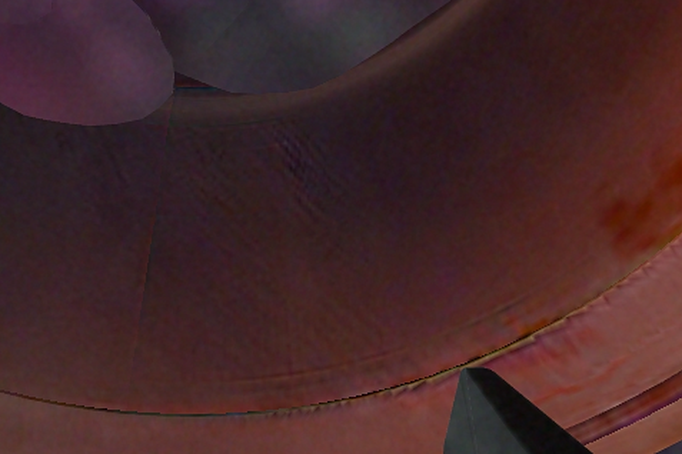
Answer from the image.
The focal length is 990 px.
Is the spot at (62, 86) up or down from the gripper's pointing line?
down
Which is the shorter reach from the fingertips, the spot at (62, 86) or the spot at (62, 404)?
spot at (62, 404)
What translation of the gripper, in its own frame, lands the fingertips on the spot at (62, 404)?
22 mm left / 67 mm down / 68 mm forward
